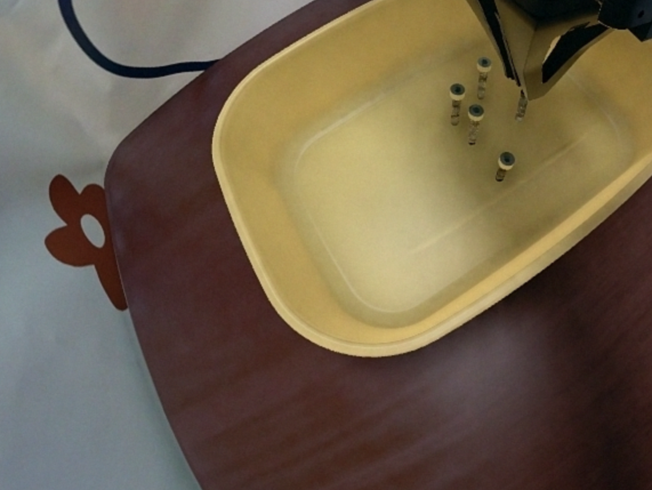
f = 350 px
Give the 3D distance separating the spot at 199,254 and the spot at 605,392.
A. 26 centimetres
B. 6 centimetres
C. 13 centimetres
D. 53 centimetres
A
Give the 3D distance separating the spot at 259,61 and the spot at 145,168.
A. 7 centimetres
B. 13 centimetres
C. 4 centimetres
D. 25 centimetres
B
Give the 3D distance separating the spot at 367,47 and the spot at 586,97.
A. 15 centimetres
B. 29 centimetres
A
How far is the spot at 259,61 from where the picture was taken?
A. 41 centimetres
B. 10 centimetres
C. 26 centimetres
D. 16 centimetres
C
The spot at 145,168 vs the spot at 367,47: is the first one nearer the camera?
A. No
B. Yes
A
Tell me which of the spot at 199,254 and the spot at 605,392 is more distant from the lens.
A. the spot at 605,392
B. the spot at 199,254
B
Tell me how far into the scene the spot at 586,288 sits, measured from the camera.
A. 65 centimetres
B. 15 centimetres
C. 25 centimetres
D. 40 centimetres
B
